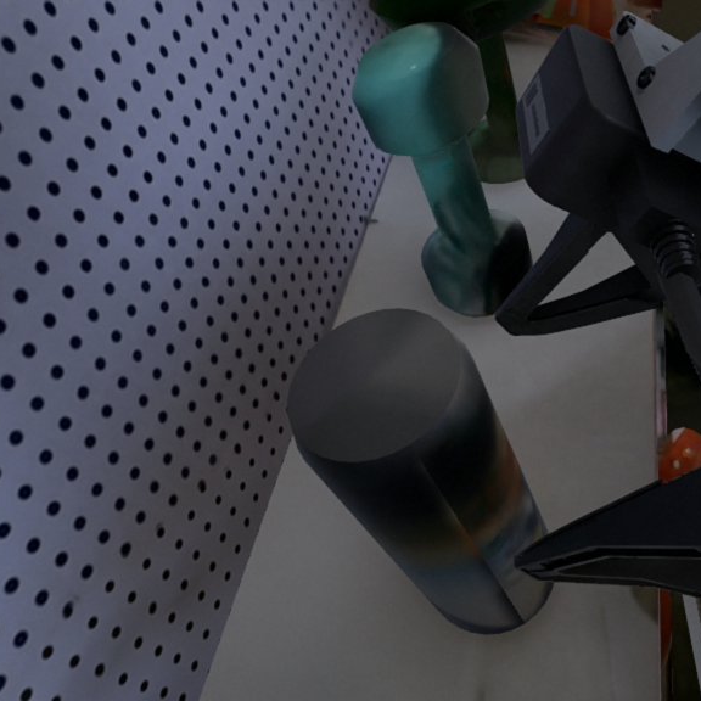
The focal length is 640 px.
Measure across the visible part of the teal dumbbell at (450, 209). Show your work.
Physical size ~ 18.7 cm
Edges: (403, 28), (478, 317)
Size in the image = sqrt((478 - 403)**2 + (317 - 28)**2) = 299 px
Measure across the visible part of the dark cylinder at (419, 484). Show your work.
Physical size ~ 6.2 cm
Edges: (367, 531), (497, 415)
Size in the image = sqrt((497 - 367)**2 + (531 - 415)**2) = 174 px
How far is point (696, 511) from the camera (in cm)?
14.1
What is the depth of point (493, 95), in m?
0.514
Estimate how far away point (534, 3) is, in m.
0.420
